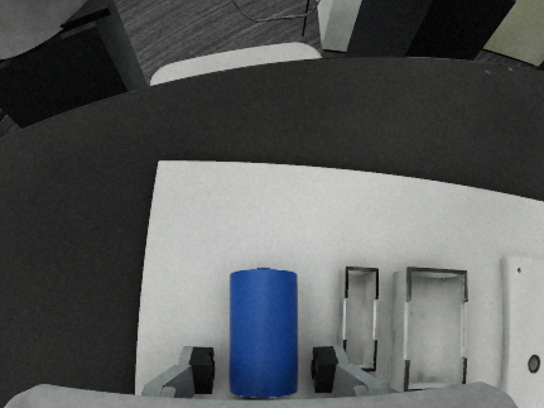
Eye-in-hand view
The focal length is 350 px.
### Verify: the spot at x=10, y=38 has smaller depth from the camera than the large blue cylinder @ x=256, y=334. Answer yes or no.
no

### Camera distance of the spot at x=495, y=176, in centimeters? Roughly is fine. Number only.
23

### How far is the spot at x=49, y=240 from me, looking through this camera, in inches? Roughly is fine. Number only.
8

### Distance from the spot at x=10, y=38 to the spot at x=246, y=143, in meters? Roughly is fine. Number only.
0.25

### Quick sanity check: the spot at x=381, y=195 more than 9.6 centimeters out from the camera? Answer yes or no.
yes

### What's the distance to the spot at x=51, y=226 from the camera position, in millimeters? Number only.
198

